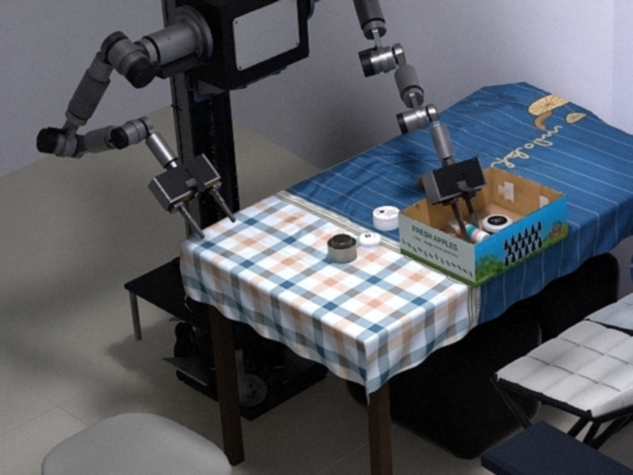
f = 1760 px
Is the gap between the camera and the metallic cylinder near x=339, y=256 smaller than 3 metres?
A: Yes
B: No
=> B
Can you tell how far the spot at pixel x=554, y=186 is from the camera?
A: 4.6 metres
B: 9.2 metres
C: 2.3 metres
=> A
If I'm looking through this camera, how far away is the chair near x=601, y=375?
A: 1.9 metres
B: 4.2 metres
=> B
